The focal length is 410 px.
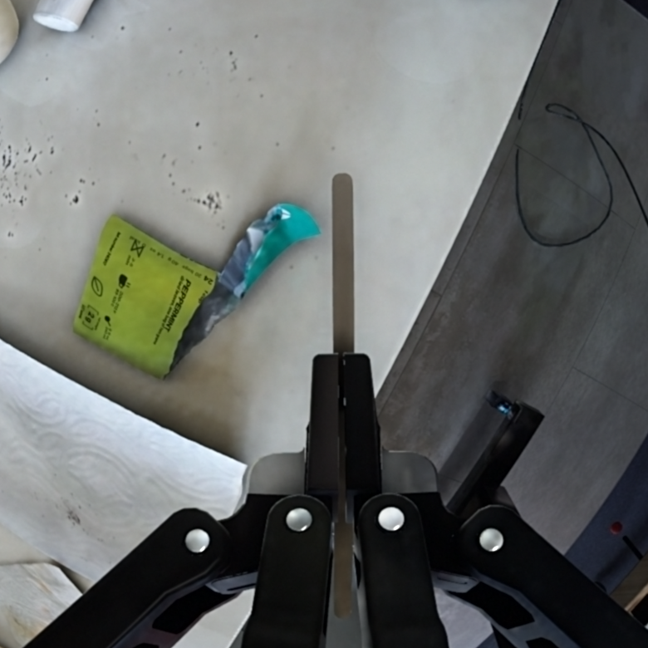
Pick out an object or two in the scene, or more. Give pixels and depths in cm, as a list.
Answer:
- white paper towel [61,469]: 20.8 cm

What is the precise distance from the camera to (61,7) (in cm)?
13.5

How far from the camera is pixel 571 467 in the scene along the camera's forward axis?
1.112 m

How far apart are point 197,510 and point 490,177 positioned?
1088 mm

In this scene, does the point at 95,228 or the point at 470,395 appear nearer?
the point at 95,228

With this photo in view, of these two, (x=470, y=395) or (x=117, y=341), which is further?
(x=470, y=395)

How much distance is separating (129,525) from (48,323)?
128 millimetres

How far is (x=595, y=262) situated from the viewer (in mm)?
987

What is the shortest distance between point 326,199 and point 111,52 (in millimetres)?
141

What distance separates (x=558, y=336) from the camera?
1.035m

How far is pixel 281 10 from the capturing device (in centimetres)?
15.5

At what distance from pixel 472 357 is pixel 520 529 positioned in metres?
1.063

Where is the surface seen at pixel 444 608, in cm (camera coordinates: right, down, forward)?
(44.5, 107.4, 125.3)

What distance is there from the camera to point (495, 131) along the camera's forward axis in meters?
0.161

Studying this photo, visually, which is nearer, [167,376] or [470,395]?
[167,376]

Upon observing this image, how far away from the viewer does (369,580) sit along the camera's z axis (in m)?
0.060

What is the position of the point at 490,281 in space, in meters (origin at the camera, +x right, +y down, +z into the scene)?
(0.436, -0.113, 1.019)

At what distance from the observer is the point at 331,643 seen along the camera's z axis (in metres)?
0.690
